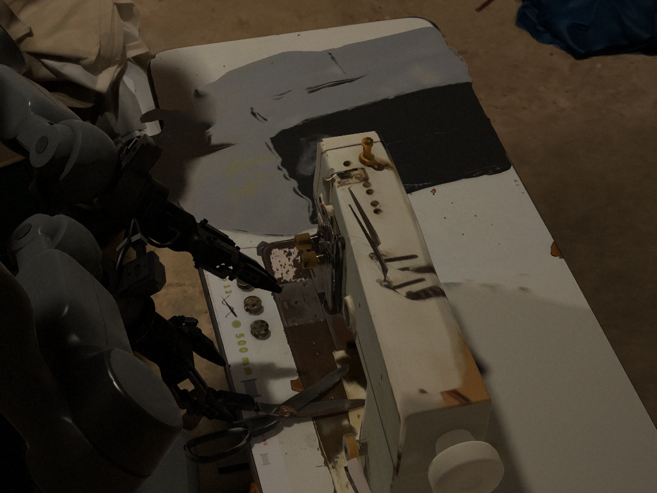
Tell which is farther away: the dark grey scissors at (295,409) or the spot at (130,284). The dark grey scissors at (295,409) is more distant.
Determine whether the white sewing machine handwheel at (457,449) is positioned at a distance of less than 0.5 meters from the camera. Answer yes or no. no
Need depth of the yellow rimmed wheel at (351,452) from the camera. It's 1.51 meters away.
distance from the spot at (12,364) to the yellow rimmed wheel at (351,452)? 0.57 meters or so.
